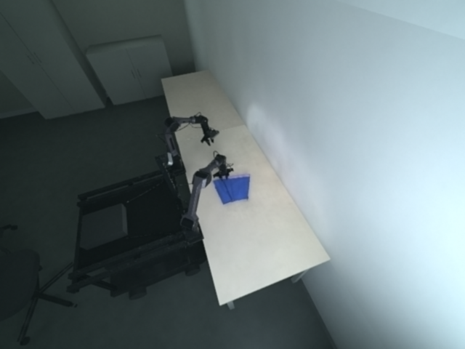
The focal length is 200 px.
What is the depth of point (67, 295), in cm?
179.3
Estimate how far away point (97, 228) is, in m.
1.307
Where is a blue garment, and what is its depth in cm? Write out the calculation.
Position in the image: (234, 193)
Edge pixels: (216, 190), (249, 187)
Size in the image = sqrt((249 - 216)^2 + (190 - 187)^2) = 33 px
Physical size ≈ 25.2 cm
Distance = focal length * physical size / size in the image = 200 * 25.2 / 33 = 152.7 cm
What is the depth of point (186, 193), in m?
2.437
